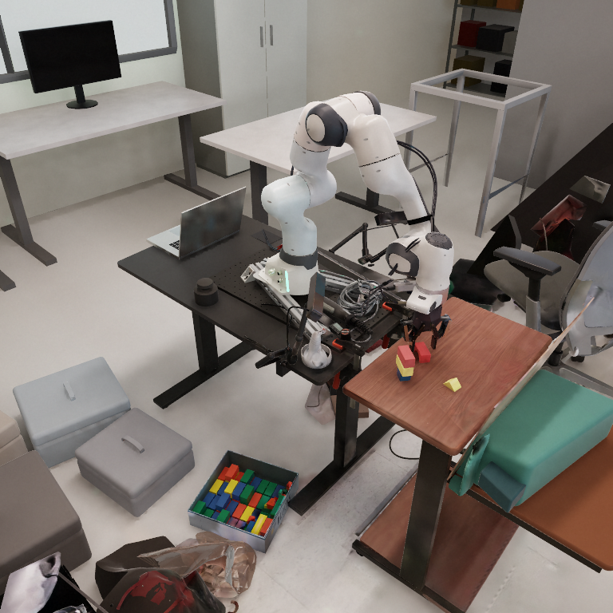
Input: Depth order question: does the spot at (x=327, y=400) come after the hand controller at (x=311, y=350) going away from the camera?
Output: yes
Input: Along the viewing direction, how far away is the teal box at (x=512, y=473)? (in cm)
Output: 136 centimetres
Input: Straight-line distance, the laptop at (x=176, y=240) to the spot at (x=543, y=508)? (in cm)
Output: 158 centimetres
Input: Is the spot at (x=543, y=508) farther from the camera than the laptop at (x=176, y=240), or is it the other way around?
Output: the laptop at (x=176, y=240)
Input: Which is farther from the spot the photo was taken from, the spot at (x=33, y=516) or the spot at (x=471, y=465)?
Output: the spot at (x=33, y=516)
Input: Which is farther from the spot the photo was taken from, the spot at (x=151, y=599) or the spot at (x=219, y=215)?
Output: the spot at (x=219, y=215)
